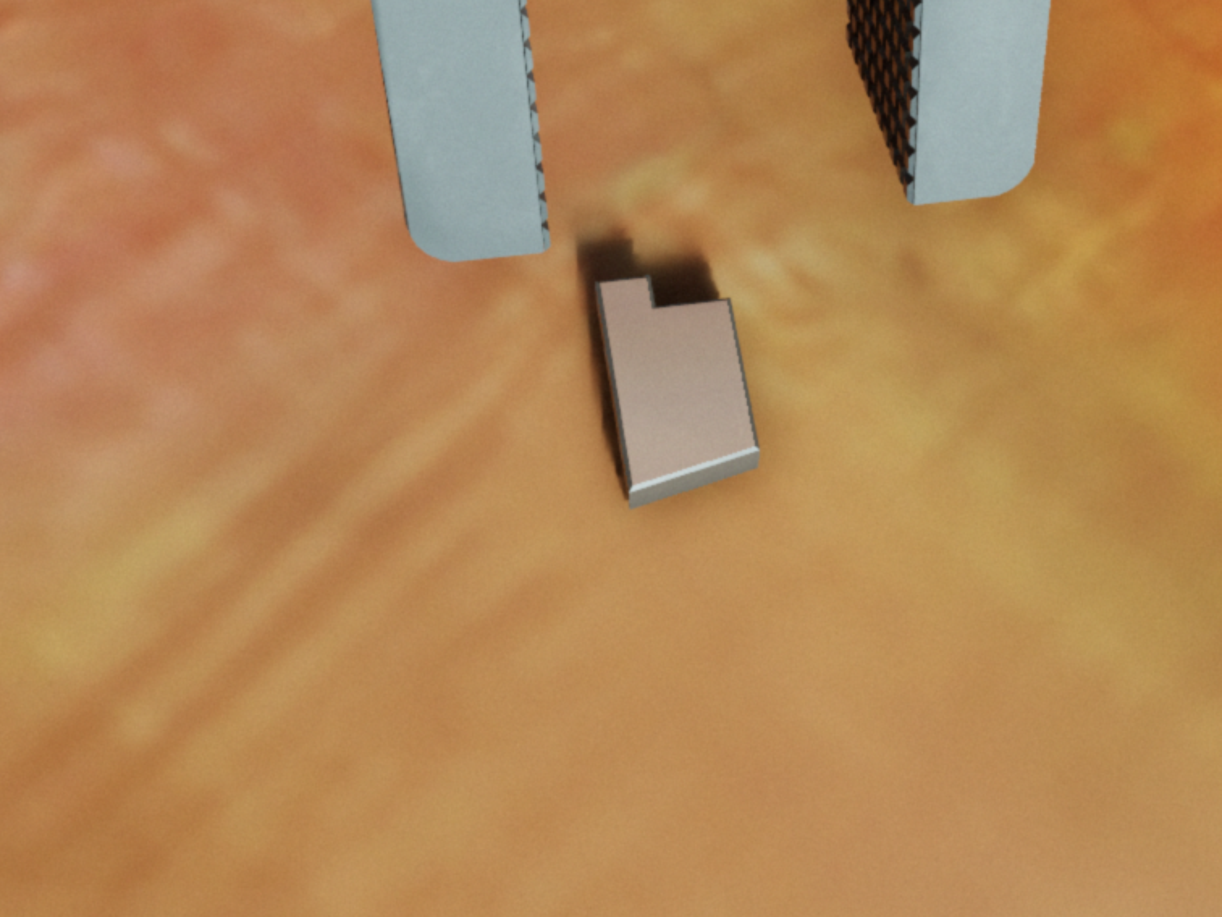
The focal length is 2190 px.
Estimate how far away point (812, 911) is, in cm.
14.3
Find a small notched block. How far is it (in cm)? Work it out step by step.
Pixel: (660, 400)
Edge pixels: (666, 305), (695, 488)
Apparent size = sqrt((695 - 666)**2 + (488 - 305)**2) = 185 px
Actual size ~ 1.4 cm
Distance from the camera = focal length * actual size / apparent size = 2190 * 1.4 / 185 = 16.6 cm
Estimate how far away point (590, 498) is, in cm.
15.5
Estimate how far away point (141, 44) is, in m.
0.170
